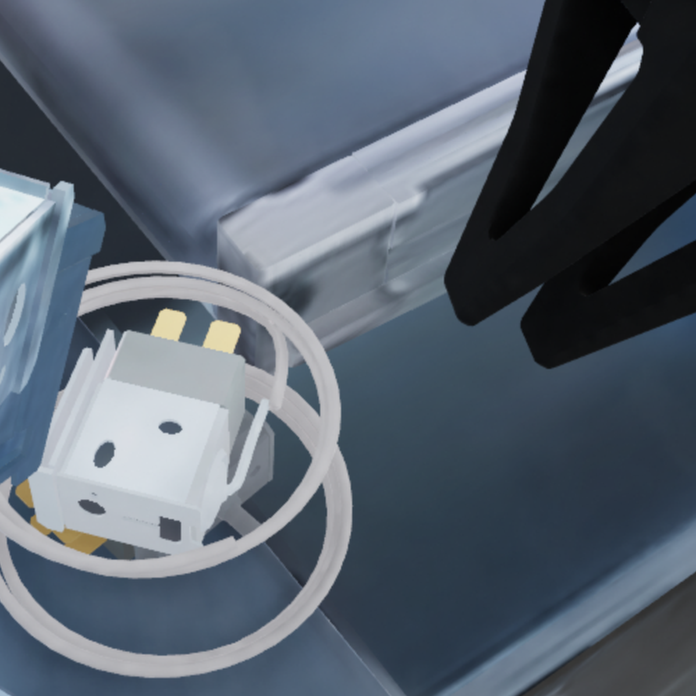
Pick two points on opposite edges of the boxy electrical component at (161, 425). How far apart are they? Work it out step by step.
Physical span ≈ 6.0 cm
Endpoints: (67, 384), (314, 492)
Span in the image = √((314 - 67)² + (492 - 384)²) = 270 px
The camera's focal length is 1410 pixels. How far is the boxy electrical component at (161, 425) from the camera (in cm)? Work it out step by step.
Depth = focal length · physical span / span in the image = 1410 · 6.0 / 270 = 31.3 cm
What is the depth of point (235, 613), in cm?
32.7
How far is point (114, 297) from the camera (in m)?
0.341
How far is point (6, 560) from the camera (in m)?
0.318
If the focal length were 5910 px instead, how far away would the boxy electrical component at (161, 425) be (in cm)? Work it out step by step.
Depth = focal length · physical span / span in the image = 5910 · 6.0 / 270 = 131.3 cm
